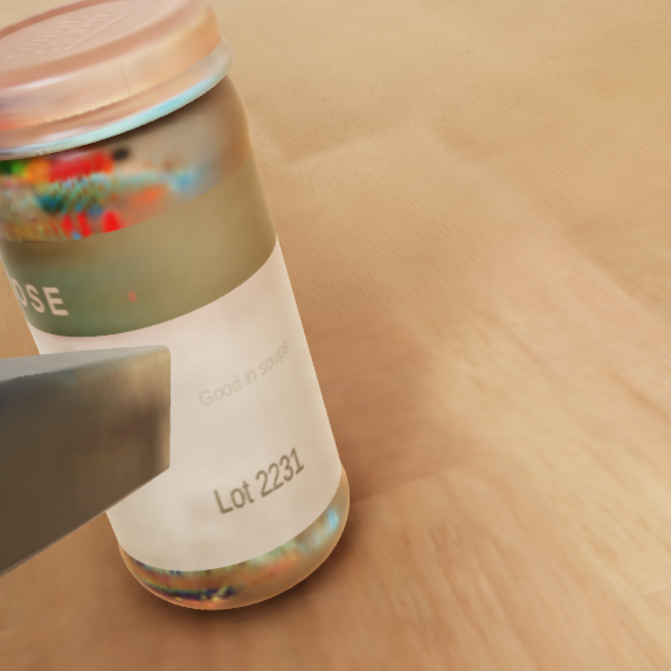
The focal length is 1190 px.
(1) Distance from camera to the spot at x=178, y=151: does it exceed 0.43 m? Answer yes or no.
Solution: no
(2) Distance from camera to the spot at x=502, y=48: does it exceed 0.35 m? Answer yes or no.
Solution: yes
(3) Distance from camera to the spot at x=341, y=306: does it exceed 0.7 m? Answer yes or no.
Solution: no
